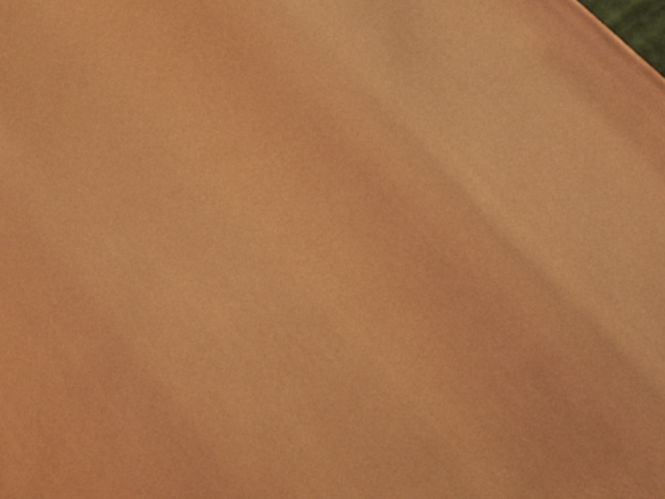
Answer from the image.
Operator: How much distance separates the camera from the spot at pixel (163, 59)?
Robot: Approximately 0.30 meters.
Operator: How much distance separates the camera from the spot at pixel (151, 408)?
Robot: Approximately 0.26 meters.
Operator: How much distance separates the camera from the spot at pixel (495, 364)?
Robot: Approximately 0.26 meters.
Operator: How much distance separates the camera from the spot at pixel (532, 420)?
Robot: Approximately 0.25 meters.
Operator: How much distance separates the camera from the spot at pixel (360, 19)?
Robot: Approximately 0.29 meters.
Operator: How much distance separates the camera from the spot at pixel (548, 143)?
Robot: Approximately 0.27 meters.
